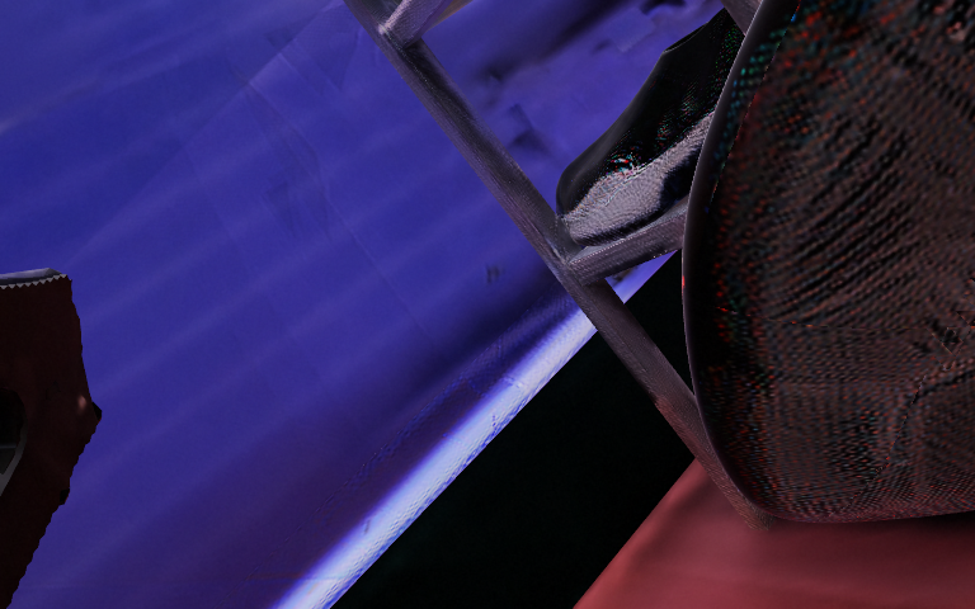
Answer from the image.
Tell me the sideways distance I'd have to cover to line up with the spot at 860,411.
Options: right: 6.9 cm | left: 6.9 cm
right: 6.9 cm
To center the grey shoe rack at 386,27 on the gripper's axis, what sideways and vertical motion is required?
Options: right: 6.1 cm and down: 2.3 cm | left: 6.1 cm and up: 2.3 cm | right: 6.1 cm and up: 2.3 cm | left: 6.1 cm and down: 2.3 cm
left: 6.1 cm and down: 2.3 cm
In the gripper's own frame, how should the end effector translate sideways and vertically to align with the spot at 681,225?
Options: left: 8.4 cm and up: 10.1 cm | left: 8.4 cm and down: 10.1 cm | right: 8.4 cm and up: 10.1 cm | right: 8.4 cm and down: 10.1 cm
right: 8.4 cm and down: 10.1 cm
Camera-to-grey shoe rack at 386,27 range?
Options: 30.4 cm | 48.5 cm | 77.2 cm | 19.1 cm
48.5 cm
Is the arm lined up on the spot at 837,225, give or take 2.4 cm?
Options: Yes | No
No
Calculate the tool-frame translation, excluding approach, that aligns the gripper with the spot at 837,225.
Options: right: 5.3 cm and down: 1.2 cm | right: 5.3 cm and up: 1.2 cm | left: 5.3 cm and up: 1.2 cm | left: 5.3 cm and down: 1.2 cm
right: 5.3 cm and down: 1.2 cm
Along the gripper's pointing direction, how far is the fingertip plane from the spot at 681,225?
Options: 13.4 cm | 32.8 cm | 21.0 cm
32.8 cm
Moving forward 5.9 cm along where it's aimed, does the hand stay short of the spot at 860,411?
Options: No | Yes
Yes
